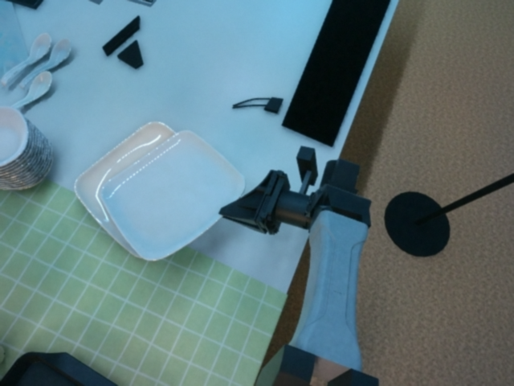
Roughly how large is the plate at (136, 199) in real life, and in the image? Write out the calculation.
Real size: about 24.1 cm
Edge pixels: (120, 231), (225, 158)
Size in the image = sqrt((225 - 120)^2 + (231 - 158)^2) = 128 px
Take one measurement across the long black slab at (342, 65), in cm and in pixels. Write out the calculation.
Real size: about 14.3 cm
Edge pixels: (310, 53), (361, 73)
Size in the image = sqrt((361 - 310)^2 + (73 - 53)^2) = 55 px
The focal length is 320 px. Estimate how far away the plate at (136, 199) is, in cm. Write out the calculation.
Depth = focal length * real size / size in the image = 320 * 24.1 / 128 = 60.2 cm
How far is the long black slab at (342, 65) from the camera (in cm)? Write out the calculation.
Depth = focal length * real size / size in the image = 320 * 14.3 / 55 = 83.2 cm
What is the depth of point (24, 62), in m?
0.755
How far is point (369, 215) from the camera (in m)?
0.428
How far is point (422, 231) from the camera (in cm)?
152.0
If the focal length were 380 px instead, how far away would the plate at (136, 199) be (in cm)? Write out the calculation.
Depth = focal length * real size / size in the image = 380 * 24.1 / 128 = 71.5 cm
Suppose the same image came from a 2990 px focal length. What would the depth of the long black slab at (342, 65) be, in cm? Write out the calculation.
Depth = focal length * real size / size in the image = 2990 * 14.3 / 55 = 777.4 cm
